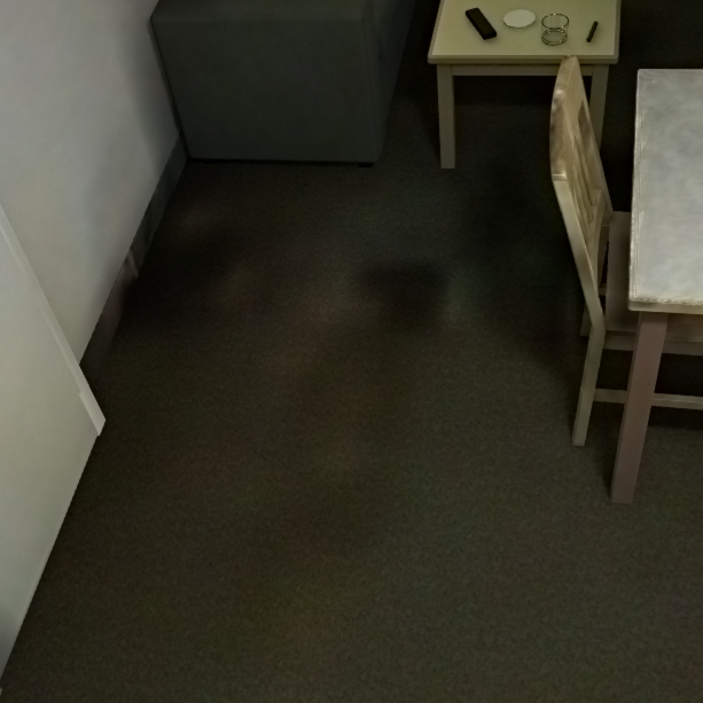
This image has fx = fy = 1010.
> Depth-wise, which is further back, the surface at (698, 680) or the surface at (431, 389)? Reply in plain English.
The surface at (431, 389).
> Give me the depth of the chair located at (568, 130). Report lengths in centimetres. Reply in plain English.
About 218cm.
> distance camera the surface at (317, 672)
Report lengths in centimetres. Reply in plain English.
I'd estimate 234cm.
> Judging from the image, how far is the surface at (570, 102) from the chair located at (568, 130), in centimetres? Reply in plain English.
About 9cm apart.
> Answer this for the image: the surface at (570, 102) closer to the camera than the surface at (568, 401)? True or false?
True
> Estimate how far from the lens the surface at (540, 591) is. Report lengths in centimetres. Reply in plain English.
Maybe 241cm.
